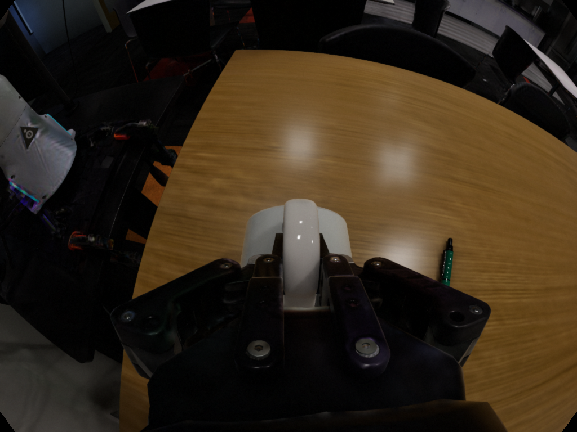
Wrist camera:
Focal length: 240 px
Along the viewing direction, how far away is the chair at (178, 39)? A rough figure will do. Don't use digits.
Thirty-four inches
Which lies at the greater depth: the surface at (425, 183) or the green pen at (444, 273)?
The surface at (425, 183)
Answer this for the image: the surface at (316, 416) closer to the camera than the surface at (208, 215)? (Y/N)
Y
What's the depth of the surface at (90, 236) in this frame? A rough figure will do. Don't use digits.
Ten inches
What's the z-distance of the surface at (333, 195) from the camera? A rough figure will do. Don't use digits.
Eleven inches
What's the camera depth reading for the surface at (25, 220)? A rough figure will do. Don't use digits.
Twelve inches
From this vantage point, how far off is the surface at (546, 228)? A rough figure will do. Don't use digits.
Ten inches
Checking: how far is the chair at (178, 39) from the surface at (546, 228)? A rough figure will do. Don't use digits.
Fifty-eight inches
